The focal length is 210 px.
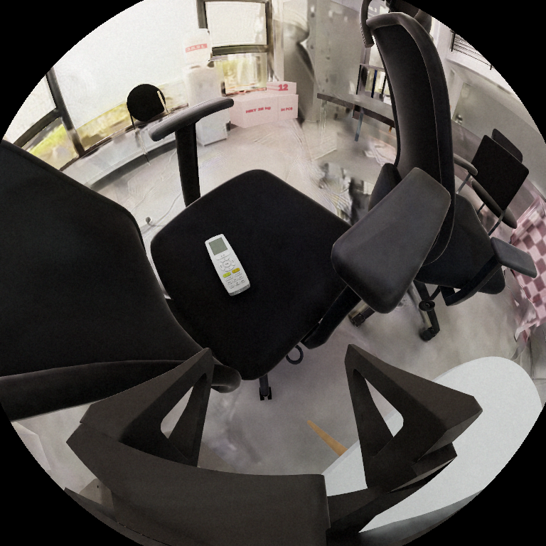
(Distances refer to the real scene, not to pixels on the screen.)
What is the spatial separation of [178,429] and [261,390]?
64.4 centimetres

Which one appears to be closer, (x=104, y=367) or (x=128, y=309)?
(x=104, y=367)

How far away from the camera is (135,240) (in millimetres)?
387

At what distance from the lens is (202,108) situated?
1.318 feet

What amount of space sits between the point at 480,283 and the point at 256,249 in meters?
0.629

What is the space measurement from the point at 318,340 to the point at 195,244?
364 millimetres

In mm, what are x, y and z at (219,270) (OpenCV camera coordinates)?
(-108, -5, 411)

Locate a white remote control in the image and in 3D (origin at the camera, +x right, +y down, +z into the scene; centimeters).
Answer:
(232, 275), at (-7.9, 0.5, 40.4)

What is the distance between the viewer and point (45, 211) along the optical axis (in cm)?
17.8

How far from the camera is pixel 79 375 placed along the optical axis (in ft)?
0.289

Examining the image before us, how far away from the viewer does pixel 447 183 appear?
0.261m

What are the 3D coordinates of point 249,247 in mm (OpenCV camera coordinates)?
(-55, -58, 476)

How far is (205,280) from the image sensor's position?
1.406 ft

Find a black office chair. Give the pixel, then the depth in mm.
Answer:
(428, 104), 201 mm

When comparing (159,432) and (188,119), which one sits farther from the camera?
(188,119)

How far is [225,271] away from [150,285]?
15.2 centimetres

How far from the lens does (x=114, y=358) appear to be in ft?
0.451

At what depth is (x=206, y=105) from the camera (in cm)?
40.7

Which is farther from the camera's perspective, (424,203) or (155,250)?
(155,250)
